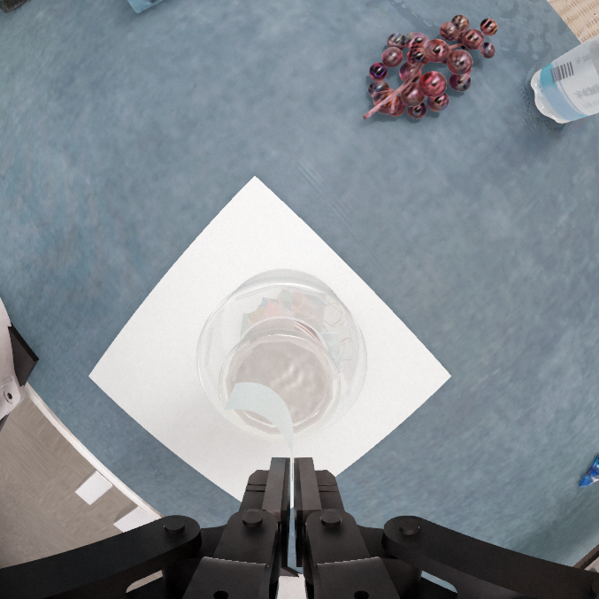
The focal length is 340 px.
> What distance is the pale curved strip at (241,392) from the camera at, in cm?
10.6 centimetres.
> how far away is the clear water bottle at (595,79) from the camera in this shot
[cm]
13.6 centimetres.
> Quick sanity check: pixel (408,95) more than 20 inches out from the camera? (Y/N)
N.
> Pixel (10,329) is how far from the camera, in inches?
9.7 inches.
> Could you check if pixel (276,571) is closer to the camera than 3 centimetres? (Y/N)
N.
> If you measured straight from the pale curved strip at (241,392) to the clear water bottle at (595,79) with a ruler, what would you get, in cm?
29.7 centimetres.
